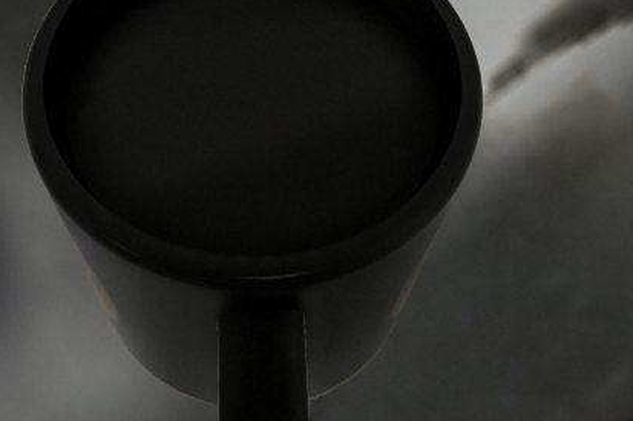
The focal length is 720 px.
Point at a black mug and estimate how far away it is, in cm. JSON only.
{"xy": [249, 95], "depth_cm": 14.4}
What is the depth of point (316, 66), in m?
0.15
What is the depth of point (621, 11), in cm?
24.2
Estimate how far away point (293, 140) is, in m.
0.14
